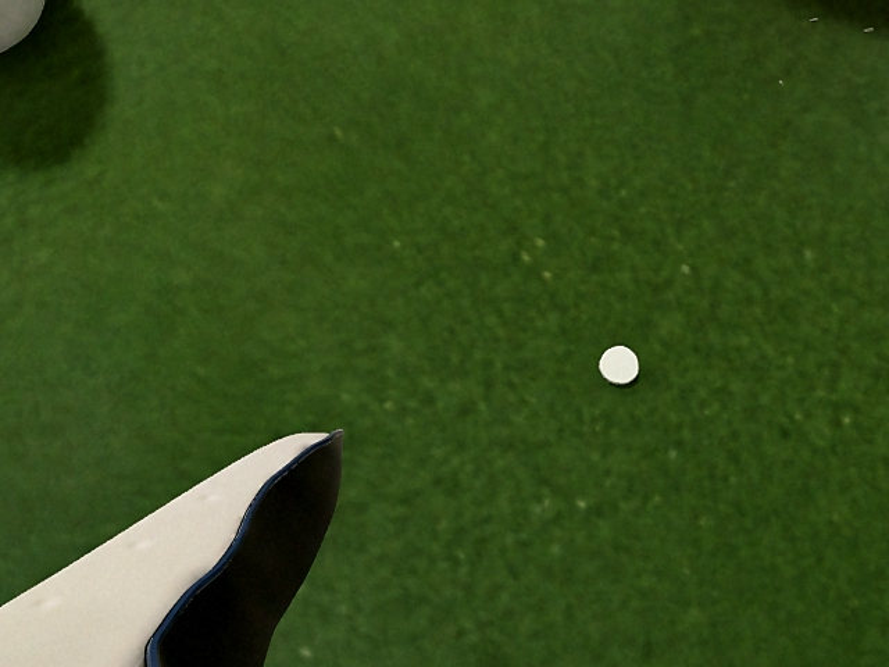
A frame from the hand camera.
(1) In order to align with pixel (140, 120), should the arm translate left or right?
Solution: left
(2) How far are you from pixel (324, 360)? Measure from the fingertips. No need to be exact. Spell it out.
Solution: six centimetres
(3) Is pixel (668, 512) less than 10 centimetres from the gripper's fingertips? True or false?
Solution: true
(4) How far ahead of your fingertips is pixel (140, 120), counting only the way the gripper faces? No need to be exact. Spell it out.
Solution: nine centimetres
